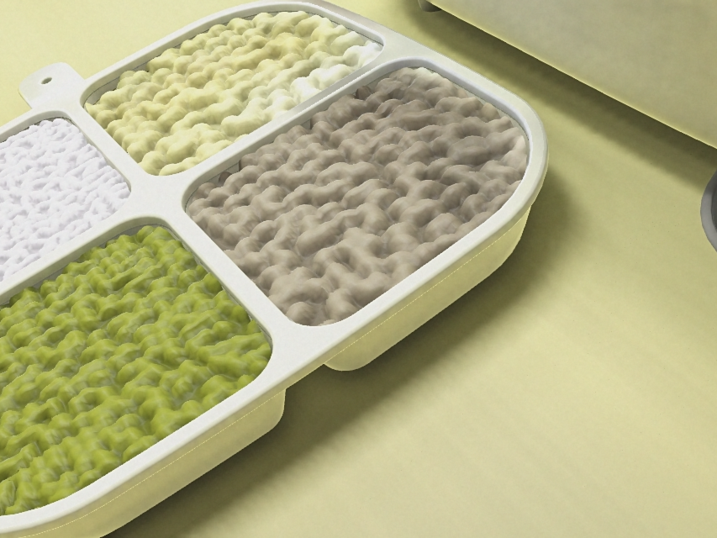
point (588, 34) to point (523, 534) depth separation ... 0.05 m.
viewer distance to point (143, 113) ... 0.29 m.
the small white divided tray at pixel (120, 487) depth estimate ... 0.18 m.
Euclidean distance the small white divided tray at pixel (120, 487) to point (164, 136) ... 0.13 m.
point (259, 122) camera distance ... 0.27 m.
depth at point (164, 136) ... 0.28 m.
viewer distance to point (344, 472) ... 0.20 m.
